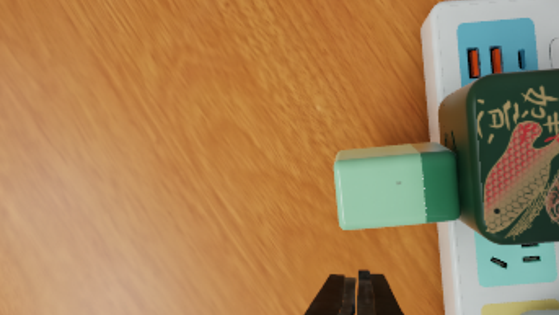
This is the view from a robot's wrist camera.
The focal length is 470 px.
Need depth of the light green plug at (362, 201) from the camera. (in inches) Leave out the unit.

7

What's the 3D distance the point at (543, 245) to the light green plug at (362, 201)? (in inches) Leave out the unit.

4

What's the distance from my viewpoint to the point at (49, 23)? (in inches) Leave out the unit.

10

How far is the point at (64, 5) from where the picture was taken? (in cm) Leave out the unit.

26

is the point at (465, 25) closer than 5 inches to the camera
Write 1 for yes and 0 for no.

0

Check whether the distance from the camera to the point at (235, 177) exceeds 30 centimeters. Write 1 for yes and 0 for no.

0

